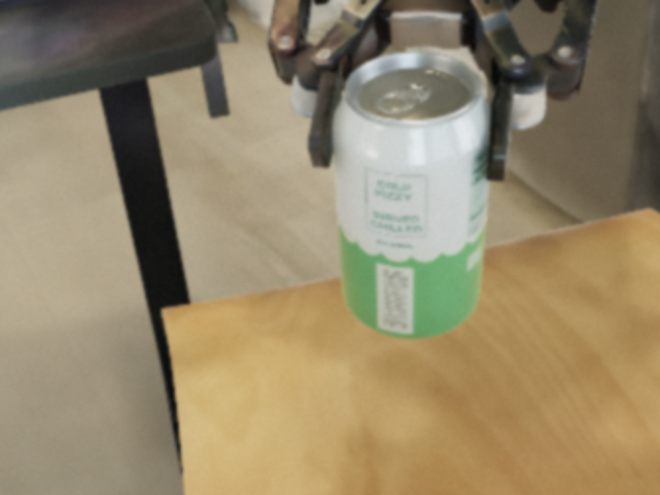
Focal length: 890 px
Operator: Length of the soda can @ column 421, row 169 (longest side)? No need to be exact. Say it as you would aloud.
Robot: Five inches.
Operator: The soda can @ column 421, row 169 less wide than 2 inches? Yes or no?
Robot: No.
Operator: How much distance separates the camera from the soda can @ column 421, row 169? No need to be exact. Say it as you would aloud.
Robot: Fourteen inches.
